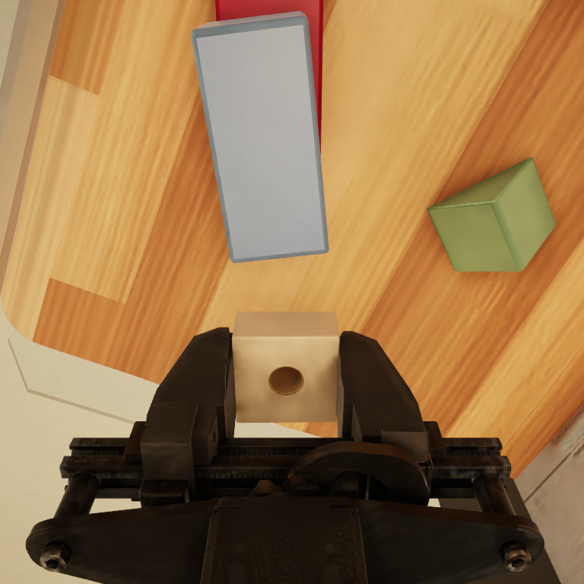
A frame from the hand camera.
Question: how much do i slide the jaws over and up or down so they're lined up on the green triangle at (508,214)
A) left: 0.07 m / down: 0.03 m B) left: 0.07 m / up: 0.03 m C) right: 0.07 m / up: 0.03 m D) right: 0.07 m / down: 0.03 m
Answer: C) right: 0.07 m / up: 0.03 m

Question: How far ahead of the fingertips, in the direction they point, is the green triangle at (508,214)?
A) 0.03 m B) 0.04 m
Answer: B) 0.04 m

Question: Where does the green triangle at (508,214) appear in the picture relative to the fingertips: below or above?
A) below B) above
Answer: B) above

